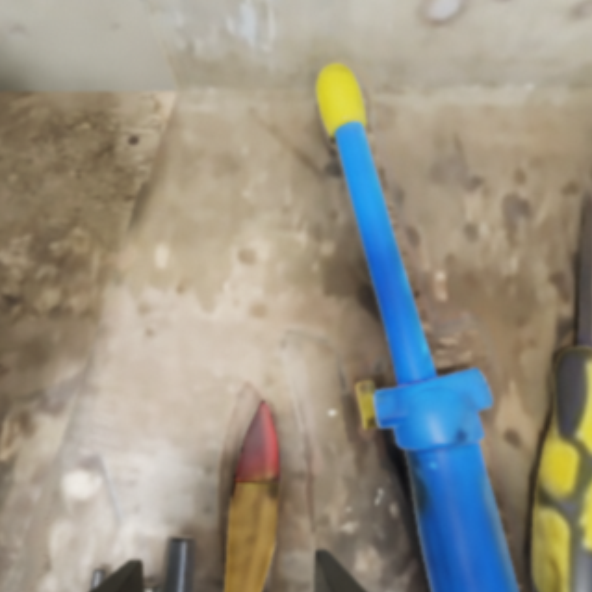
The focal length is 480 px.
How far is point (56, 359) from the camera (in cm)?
19.8
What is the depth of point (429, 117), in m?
0.230
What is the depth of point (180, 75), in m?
0.231
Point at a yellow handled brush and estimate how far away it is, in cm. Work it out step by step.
Pixel: (253, 565)
Opposite edges: (228, 530), (276, 535)
Size in pixels = sqrt((276 - 228)^2 + (535 - 530)^2) = 48 px
Physical size: about 1.7 cm
Distance = focal length * physical size / size in pixels = 480 * 1.7 / 48 = 17.0 cm
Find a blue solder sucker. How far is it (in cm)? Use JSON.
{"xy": [427, 411], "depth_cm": 16.0}
